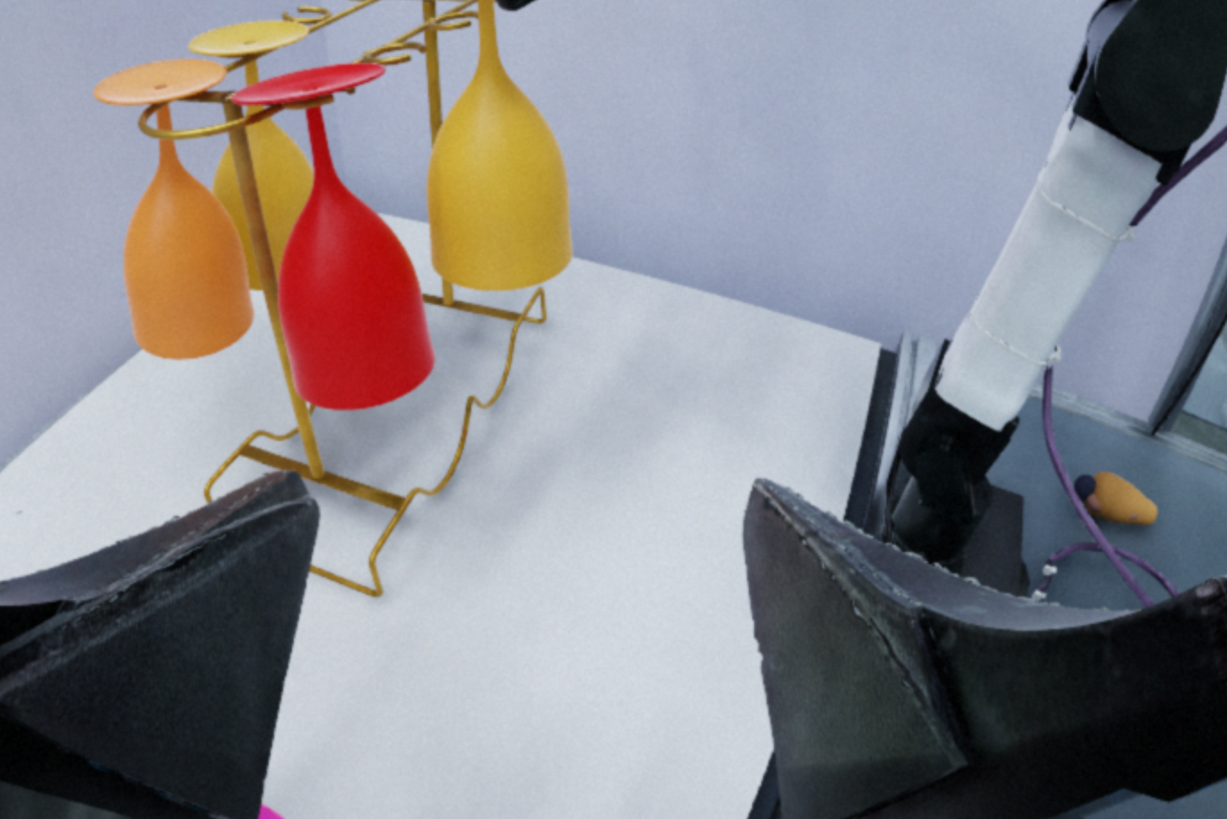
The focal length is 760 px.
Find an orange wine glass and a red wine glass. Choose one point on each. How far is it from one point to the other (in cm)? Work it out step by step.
Orange wine glass: at (196, 289), depth ≈ 41.0 cm
Red wine glass: at (364, 353), depth ≈ 37.6 cm
Difference across the image ≈ 11.6 cm
Depth difference = 41.0 - 37.6 = 3.4 cm
Total distance = sqrt(difference across the image^2 + depth difference^2) = sqrt(11.6^2 + 3.4^2) = 12.1 cm
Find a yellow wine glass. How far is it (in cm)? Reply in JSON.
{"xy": [486, 192], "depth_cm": 36.9}
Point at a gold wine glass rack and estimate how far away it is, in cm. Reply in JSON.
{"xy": [257, 230], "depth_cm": 40.0}
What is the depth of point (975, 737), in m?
0.060
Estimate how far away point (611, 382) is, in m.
0.677
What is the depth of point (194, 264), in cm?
40.3
